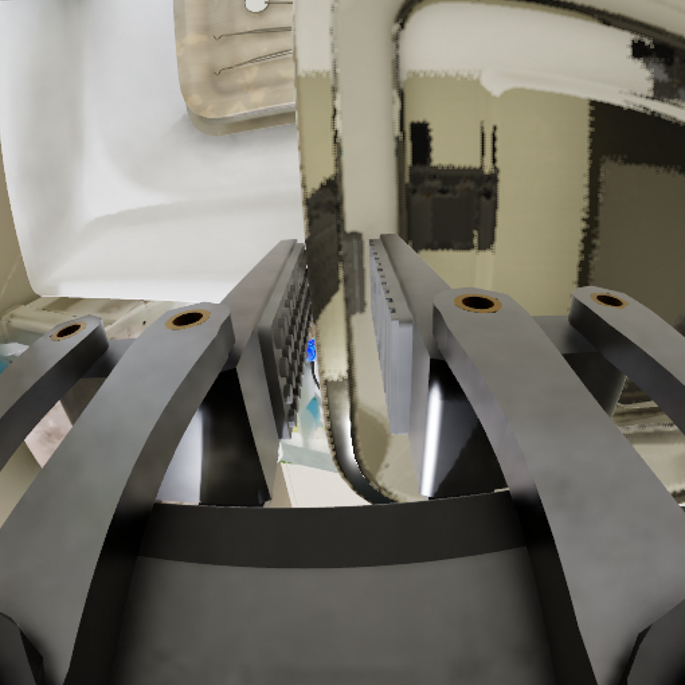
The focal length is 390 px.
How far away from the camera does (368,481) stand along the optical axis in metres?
0.131

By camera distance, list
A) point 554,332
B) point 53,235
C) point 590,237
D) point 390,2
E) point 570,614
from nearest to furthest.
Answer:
point 570,614
point 554,332
point 390,2
point 590,237
point 53,235

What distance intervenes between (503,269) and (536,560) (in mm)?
114

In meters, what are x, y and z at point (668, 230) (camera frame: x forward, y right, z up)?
(0.098, 0.114, 0.040)

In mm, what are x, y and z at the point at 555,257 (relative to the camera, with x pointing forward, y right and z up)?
(113, 70, 29)

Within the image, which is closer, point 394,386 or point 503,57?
point 394,386

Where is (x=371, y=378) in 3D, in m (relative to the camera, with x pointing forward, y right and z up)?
(0.123, 0.009, -0.011)

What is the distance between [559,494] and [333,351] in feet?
0.296

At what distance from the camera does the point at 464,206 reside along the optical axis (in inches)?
4.43

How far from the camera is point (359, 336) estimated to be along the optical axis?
0.109 meters

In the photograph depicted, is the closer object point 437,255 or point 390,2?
point 390,2

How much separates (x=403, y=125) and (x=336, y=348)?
0.070m

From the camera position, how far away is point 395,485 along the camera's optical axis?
5.32 inches

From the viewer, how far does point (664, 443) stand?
130mm

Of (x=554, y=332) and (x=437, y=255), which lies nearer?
(x=554, y=332)

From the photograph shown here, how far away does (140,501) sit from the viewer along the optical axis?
2.3 centimetres

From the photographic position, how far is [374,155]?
0.097 meters

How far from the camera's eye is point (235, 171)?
0.272m

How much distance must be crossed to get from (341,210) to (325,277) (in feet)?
0.058

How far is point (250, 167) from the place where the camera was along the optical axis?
27.0 centimetres

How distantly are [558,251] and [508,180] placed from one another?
2.9 cm

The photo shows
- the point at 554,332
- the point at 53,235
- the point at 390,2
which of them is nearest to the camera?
the point at 554,332

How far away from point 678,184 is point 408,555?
0.147m
